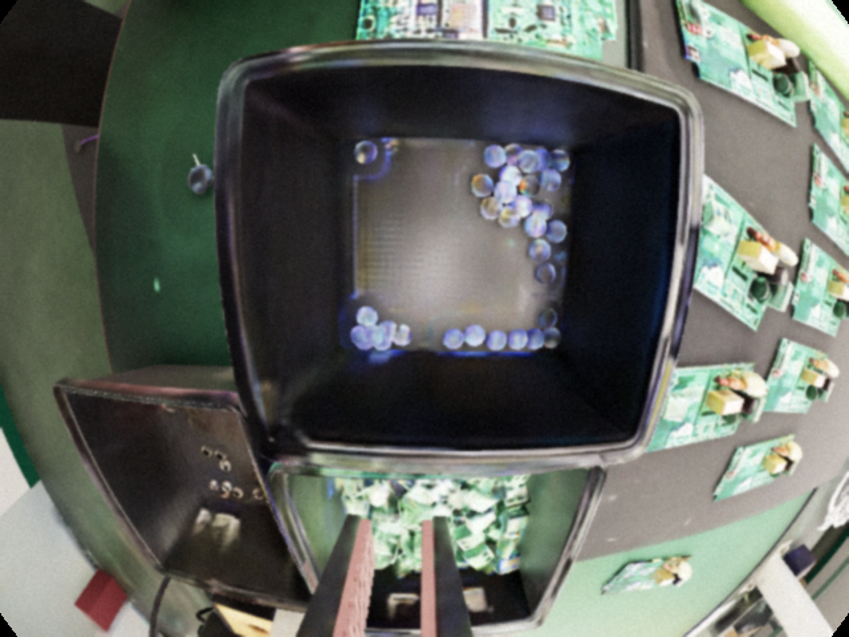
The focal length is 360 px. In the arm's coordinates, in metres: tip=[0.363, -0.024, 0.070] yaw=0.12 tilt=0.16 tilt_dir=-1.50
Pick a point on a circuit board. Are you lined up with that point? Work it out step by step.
Circuit board: at (759, 470)
Where the gripper would land: (404, 458)
Gap right in the image ≈ 0.247 m
Gap up in the image ≈ -0.059 m
Image right, in the arm's axes = (cos(yaw), sin(yaw)) = (cos(0.12), sin(0.12)) = (0.993, 0.120)
Image up, in the arm's axes = (-sin(yaw), cos(yaw)) = (-0.120, 0.993)
Move = gap right × image right + gap up × image up = 0.247 × (0.993, 0.120) + (-0.059) × (-0.120, 0.993) = (0.252, -0.029) m
New position = tip + move = (0.363, -0.024) + (0.252, -0.029) = (0.615, -0.053) m
Length of the move = √(0.252² + (-0.029)²) = 0.254 m
Lined up (within 0.02 m)? 0.254 ≥ 0.02, so no
